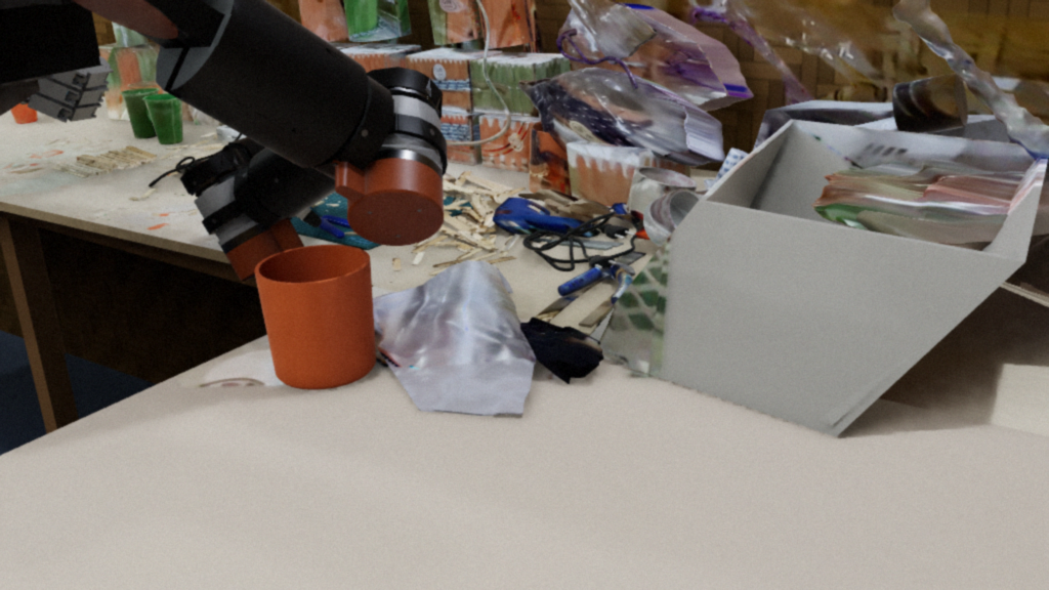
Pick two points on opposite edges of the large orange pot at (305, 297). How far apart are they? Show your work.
Real span ~ 10.1 cm
Opposite edges: (265, 326), (372, 308)
Apparent span = sqrt((372 - 265)**2 + (326 - 308)**2) = 109 px
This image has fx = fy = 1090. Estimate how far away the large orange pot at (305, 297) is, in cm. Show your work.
Distance = focal length * real span / apparent span = 1090 * 10.1 / 109 = 101.0 cm
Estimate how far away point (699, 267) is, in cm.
103.7
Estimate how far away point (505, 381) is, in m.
0.999
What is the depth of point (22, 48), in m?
1.087
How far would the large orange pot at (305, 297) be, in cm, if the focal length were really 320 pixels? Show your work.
Distance = focal length * real span / apparent span = 320 * 10.1 / 109 = 29.7 cm
